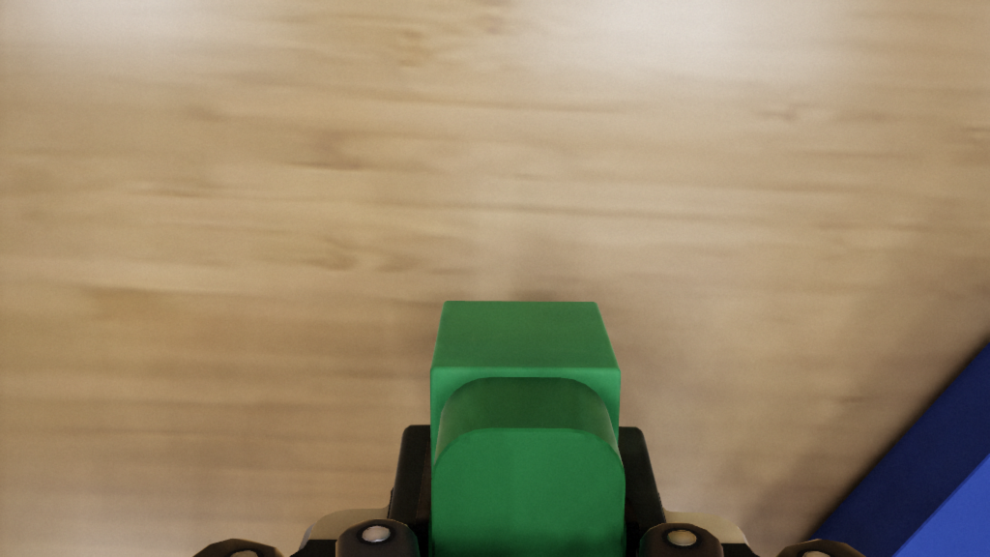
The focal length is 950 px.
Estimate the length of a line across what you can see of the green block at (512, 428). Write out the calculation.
True span ≈ 3.1 cm
Edge pixels: (430, 428), (618, 428)
Span in pixels = 618 - 430 = 188 px
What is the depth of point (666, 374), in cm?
23.0
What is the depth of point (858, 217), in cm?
22.1
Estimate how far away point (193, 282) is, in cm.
22.4
